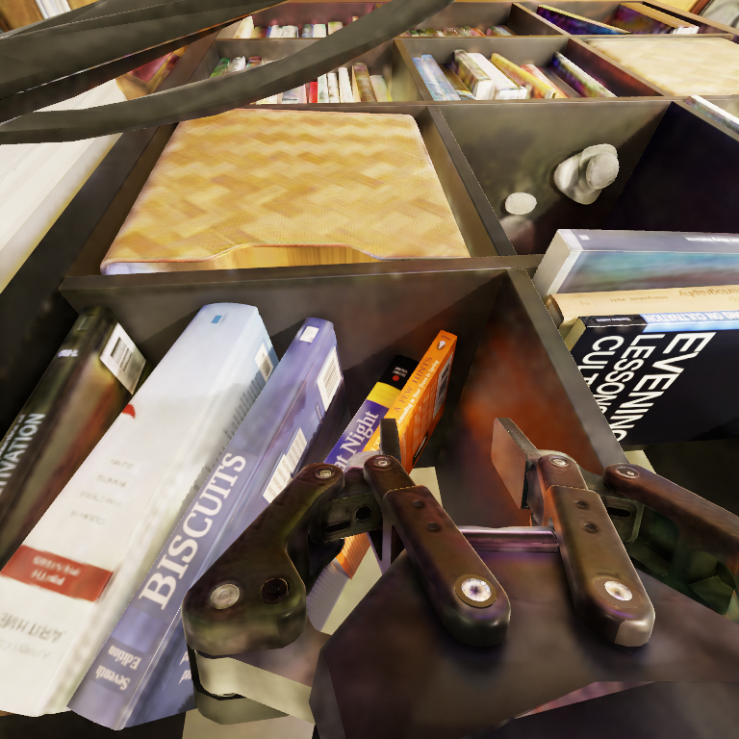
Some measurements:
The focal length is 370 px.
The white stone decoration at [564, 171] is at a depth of 22.8 inches.
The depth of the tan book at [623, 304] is 10.7 inches.
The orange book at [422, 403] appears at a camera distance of 12.4 inches.
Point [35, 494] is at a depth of 8.4 inches.
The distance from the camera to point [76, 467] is 9.7 inches.
